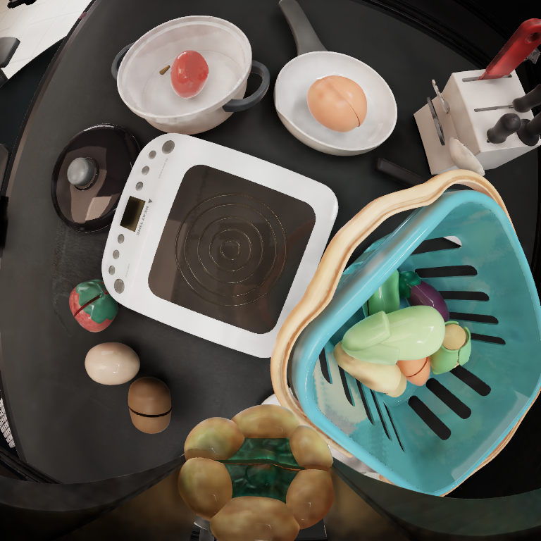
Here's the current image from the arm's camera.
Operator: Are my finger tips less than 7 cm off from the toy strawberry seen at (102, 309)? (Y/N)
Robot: N
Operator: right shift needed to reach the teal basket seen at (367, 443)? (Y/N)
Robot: Y
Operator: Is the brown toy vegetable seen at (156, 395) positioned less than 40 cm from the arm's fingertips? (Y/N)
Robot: Y
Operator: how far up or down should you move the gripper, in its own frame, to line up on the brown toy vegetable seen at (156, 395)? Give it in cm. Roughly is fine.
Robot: 7 cm down
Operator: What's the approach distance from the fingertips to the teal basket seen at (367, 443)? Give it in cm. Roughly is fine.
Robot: 4 cm
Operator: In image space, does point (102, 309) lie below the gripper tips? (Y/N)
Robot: N
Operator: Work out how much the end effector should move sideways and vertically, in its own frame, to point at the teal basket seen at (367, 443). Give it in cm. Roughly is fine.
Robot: 7 cm right; 5 cm down
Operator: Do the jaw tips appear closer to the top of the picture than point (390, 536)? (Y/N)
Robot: Y
